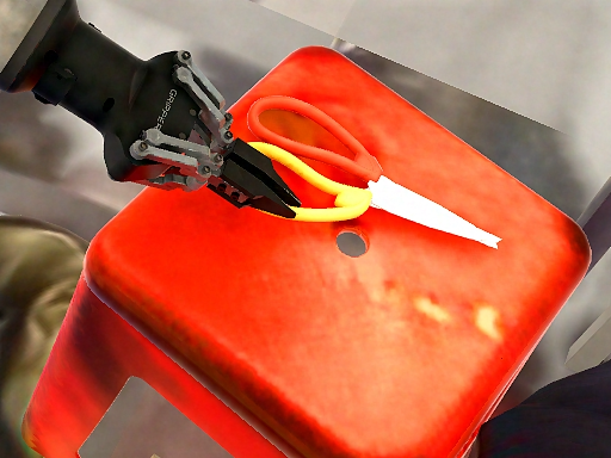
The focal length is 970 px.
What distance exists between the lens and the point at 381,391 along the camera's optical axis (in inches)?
23.41

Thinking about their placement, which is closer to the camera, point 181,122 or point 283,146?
point 181,122

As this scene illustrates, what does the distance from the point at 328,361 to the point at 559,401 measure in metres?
0.139

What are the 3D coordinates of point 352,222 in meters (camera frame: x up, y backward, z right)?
(0.004, -0.659, 0.032)

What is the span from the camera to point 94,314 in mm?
637

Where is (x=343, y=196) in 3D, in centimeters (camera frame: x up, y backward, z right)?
(2.2, -63.9, 2.5)

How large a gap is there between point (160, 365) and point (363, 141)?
0.711 feet

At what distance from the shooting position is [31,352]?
915 millimetres

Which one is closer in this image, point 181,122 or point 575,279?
point 181,122

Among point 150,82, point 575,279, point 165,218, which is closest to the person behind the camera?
point 150,82

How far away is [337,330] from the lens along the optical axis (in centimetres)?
61.2

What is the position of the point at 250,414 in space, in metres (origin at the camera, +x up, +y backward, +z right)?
(-0.112, -0.584, -0.033)

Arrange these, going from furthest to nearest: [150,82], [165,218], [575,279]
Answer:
[575,279] → [165,218] → [150,82]

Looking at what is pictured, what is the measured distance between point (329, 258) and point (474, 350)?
0.111 meters

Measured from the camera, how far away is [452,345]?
0.622m

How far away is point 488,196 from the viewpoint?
0.694 m

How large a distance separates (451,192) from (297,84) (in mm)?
139

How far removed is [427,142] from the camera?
0.711m

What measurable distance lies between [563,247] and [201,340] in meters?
0.267

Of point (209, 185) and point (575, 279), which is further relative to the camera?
point (575, 279)

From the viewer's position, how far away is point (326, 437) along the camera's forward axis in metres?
0.572

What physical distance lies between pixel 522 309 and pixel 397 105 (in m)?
0.182

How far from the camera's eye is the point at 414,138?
27.96 inches
